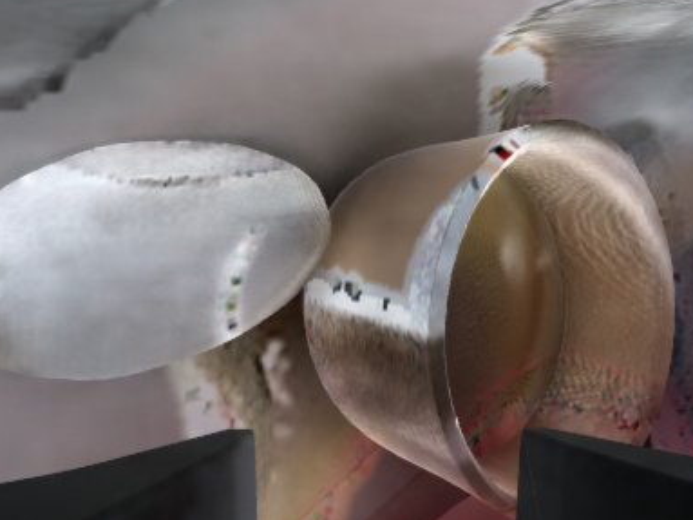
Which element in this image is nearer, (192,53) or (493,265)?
(192,53)

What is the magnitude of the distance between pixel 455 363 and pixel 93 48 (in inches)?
3.15

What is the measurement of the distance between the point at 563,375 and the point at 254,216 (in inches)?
2.61

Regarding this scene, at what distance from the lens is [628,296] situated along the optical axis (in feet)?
0.539

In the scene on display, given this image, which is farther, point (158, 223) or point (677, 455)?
point (158, 223)

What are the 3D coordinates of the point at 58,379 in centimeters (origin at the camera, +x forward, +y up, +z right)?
(13.8, -1.8, -4.2)

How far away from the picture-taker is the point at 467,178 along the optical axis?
0.129 metres

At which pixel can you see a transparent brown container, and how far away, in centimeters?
(487,319), 16.3 centimeters

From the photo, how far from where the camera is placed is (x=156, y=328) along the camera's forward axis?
14.3 centimetres

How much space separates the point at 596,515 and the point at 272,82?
0.089 m

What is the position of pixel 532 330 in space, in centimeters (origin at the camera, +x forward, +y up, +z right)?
(17.0, -1.3, 3.4)

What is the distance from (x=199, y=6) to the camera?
0.107 m

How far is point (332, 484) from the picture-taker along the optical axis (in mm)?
175

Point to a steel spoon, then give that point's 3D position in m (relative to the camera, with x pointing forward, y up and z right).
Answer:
[105,218], at (0.137, 0.006, -0.035)

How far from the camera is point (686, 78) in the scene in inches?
7.59

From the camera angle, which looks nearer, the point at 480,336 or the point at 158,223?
the point at 158,223

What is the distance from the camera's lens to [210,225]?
145 mm

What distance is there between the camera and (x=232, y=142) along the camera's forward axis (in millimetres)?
142

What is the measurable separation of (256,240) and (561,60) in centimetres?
6.1
